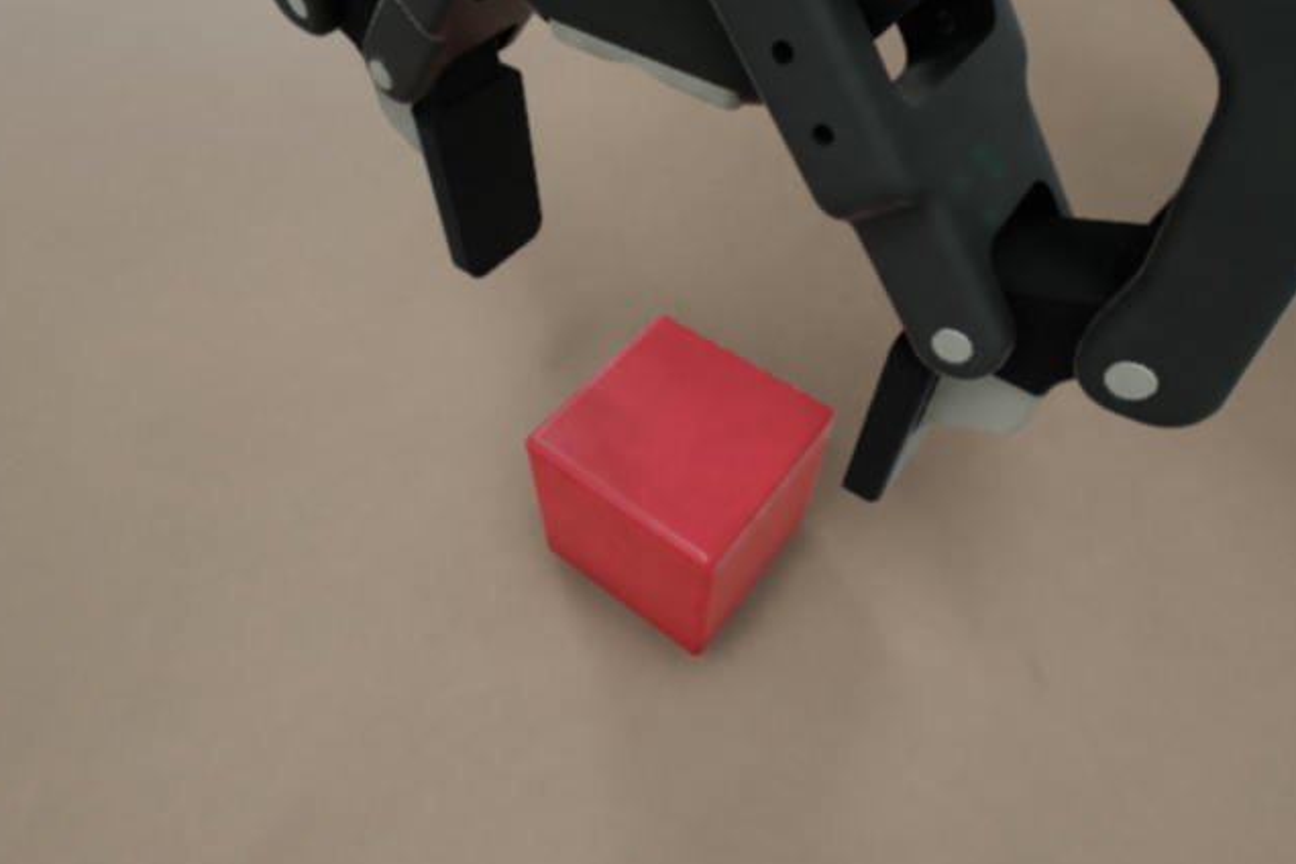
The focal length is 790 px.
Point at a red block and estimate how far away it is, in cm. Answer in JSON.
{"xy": [612, 467], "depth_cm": 16.5}
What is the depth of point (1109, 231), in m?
0.09
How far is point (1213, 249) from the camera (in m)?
0.07
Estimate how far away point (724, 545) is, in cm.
15.4
